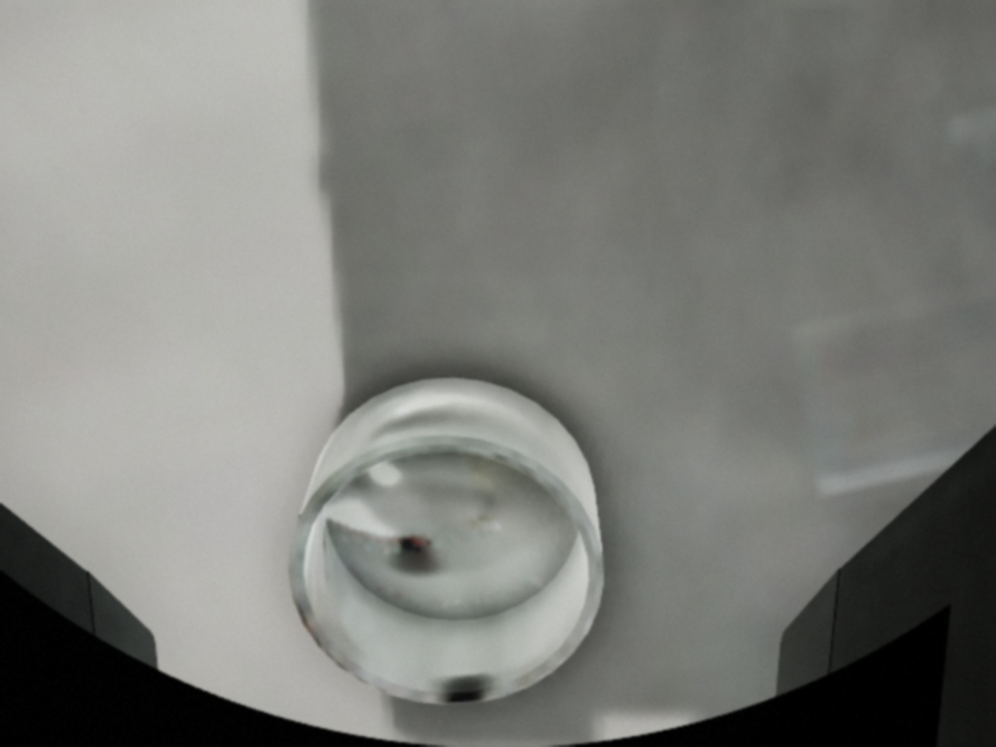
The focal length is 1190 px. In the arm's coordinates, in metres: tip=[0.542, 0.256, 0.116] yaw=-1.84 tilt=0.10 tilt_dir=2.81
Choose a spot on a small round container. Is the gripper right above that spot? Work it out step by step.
Small round container: at (466, 564)
Going straight down, the gripper lands at: (472, 484)
Offset right in the image ≈ 0.000 m
Offset up in the image ≈ -0.010 m
Image right, in the arm's axes = (cos(yaw), sin(yaw)) = (cos(-1.84), sin(-1.84)) = (-0.266, -0.964)
Image up, in the arm's axes = (-sin(yaw), cos(yaw)) = (0.964, -0.266)
Move = offset right · image right + offset up · image up = 0.000 · (-0.266, -0.964) + (-0.010) · (0.964, -0.266) = (-0.010, 0.003) m
Target = tip + move = (0.542, 0.256) + (-0.010, 0.003) = (0.532, 0.259) m
Distance to move = √((-0.010)² + 0.003²) = 0.010 m
Lined up (within 0.02 m)? 0.010 < 0.02, so yes
